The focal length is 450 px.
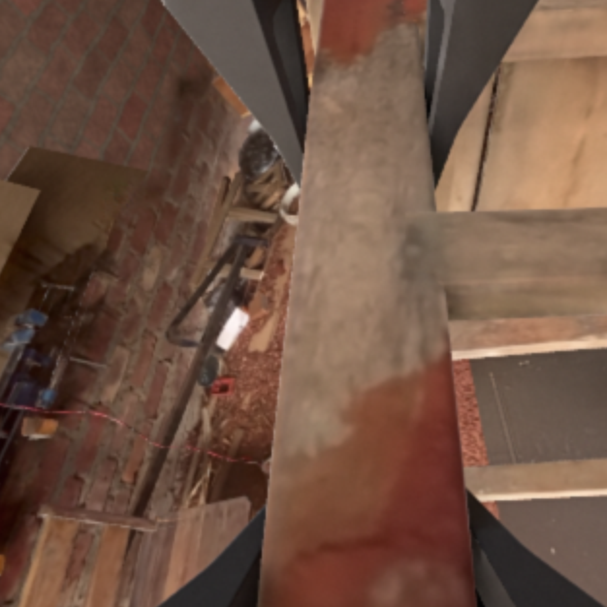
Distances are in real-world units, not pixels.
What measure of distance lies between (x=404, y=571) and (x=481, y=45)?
117 mm

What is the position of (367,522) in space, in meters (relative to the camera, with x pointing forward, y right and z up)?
(0.074, 0.013, -0.039)

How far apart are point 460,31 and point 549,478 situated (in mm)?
292

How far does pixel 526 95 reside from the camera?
223 millimetres

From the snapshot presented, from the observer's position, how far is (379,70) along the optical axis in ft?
0.513

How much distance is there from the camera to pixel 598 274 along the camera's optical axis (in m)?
0.095

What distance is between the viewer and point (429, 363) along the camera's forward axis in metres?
0.089

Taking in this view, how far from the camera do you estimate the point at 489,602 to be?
6.2cm

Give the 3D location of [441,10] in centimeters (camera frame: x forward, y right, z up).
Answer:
(14.5, 4.7, 8.9)

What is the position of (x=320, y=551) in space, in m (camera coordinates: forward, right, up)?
(0.073, 0.004, -0.043)

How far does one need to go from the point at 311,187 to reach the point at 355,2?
0.105 meters

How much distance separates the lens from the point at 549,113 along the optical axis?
229 millimetres

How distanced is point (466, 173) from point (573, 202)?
0.077 metres

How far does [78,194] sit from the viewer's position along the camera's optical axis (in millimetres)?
1770

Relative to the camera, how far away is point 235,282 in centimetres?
200.3

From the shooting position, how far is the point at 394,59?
0.159 meters
